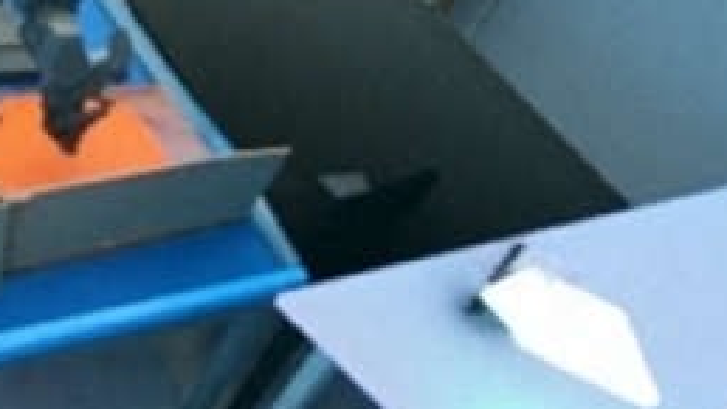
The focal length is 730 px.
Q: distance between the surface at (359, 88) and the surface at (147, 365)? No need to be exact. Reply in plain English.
Estimated: 77 cm.
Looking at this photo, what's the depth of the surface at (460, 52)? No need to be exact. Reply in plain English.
Looks like 202 cm.
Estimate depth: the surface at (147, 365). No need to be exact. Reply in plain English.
Around 151 cm.
